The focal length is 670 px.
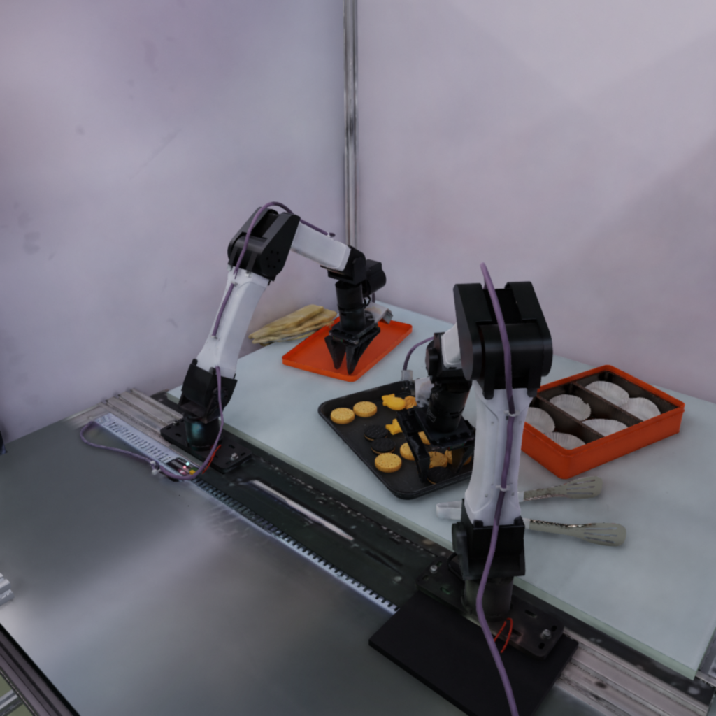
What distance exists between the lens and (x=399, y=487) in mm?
1157

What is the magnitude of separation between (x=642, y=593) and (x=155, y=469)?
821 mm

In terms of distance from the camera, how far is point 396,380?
1.501m

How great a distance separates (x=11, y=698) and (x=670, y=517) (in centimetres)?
140.9

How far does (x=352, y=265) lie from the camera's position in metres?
1.384

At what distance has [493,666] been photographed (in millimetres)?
827

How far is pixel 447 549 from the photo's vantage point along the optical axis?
105.1 centimetres

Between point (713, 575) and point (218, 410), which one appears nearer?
point (713, 575)

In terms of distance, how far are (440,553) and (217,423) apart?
47.1 centimetres

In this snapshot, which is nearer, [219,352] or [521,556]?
[521,556]

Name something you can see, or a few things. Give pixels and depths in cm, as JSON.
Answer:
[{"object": "tan folded cloth", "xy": [316, 317], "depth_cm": 175.0}, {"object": "orange box", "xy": [650, 431], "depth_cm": 125.3}]

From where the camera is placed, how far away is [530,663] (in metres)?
0.831

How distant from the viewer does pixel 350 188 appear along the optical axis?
180.0cm

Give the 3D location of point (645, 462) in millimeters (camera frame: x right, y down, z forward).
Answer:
(528, 192, 1220)

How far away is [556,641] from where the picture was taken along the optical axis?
2.806ft

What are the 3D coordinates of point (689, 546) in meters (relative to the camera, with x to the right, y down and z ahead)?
(0.512, 0.291, 1.027)

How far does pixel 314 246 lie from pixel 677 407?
774 millimetres

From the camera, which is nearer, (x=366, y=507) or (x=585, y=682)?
(x=585, y=682)
